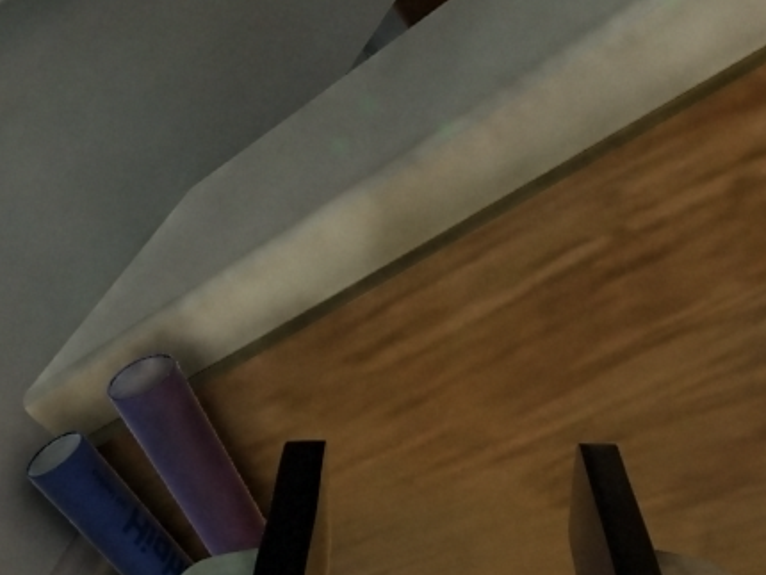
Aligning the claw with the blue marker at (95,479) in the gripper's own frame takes ten centimetres to the left and six centimetres down.
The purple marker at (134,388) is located ten centimetres from the end effector's fingertips.
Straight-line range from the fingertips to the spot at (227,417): ten centimetres.
